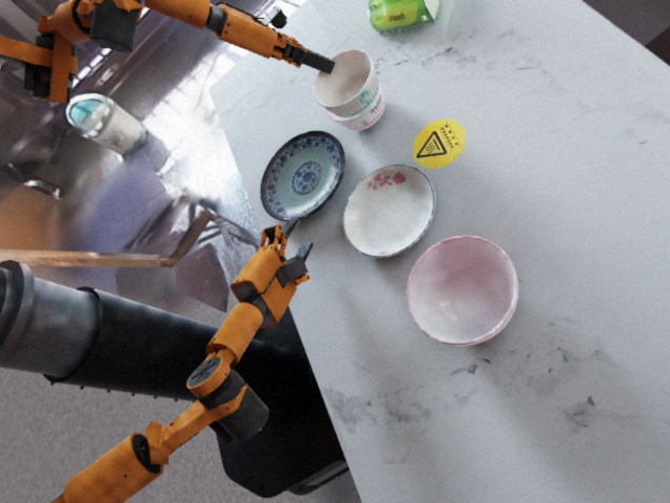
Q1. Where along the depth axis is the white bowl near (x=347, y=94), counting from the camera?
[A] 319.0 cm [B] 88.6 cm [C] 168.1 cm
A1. B

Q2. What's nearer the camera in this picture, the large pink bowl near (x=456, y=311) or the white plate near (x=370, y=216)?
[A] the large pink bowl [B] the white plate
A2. A

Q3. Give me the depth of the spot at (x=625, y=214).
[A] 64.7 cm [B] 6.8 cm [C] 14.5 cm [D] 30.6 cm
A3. A

